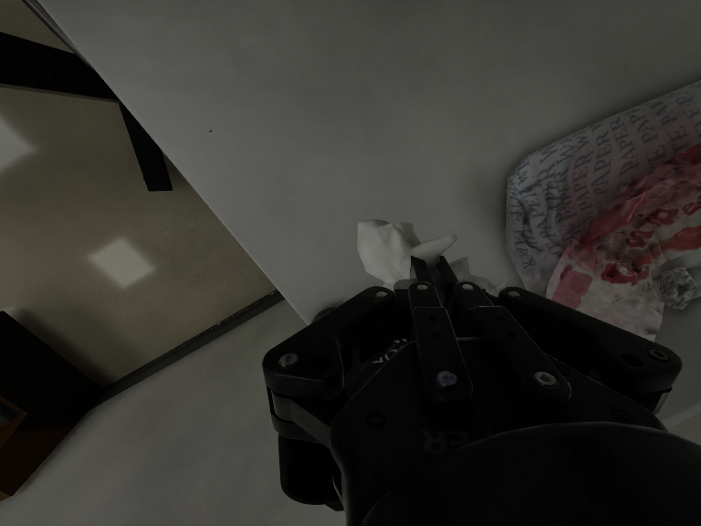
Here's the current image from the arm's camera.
Measure how far the crumpled white tissue seen at column 378, row 247 and the spot at column 205, row 385 are from each other. Reply in plain English.
Answer: My estimate is 39.9 inches.
does the crumpled white tissue seen at column 378, row 247 exceed 10 inches in distance from the camera
(yes/no)
Answer: no
What distance is the spot at column 694, row 404 from the camera at? Reply in plain English.
Answer: It's roughly 10.9 inches from the lens.
Using depth, how far is the spot at column 251, row 28 from the spot at column 154, row 138? Reply in plain English.
Answer: Best guess: 5.3 inches.
